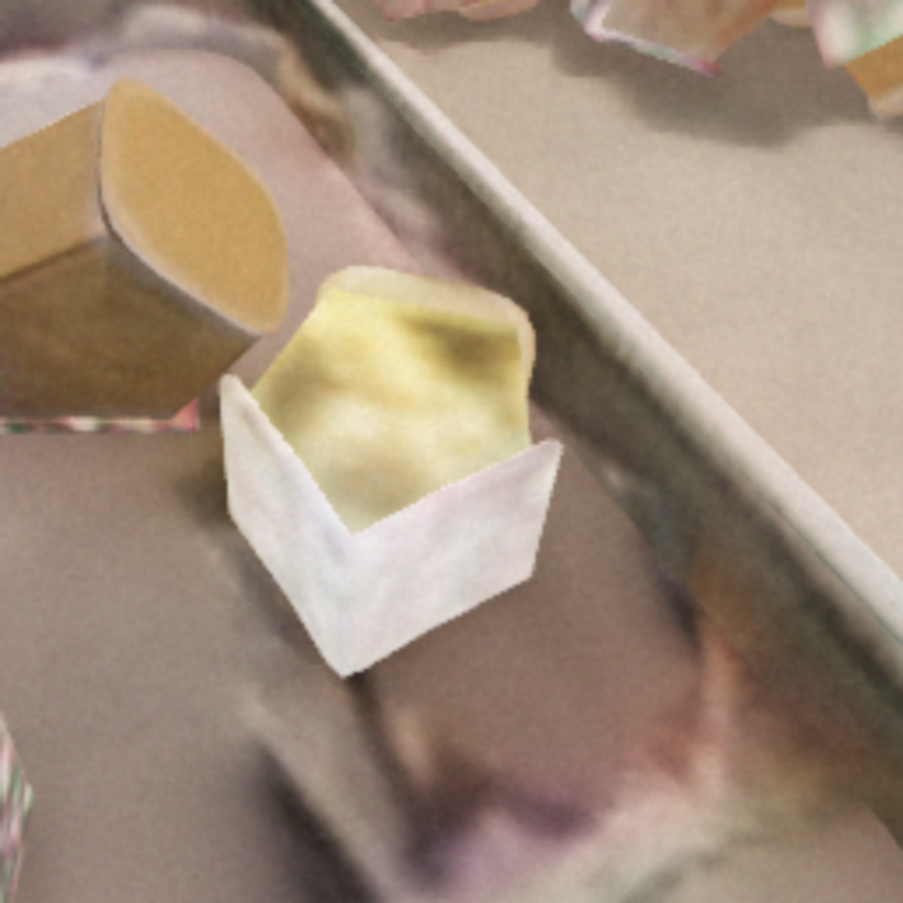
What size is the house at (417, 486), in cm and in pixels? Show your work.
Real size ≈ 7.6 cm
Edges: (315, 300), (481, 601)
Apparent size = √((481 − 315)² + (601 − 300)²) = 344 px
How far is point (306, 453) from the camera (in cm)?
22.9
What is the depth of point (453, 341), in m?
0.254
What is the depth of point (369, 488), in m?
0.225
